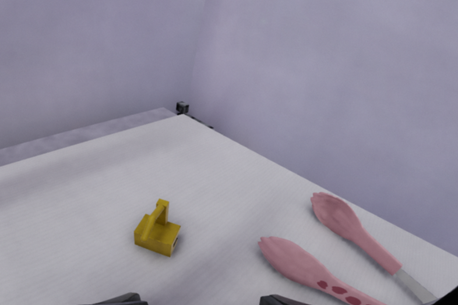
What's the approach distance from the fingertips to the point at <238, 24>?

about 31.9 centimeters

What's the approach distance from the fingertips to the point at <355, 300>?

about 2.0 centimeters

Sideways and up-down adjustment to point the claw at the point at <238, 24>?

5.4 centimeters to the right, 15.8 centimeters up

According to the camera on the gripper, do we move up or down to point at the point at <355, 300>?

down

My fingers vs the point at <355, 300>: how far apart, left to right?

10.9 centimeters to the right

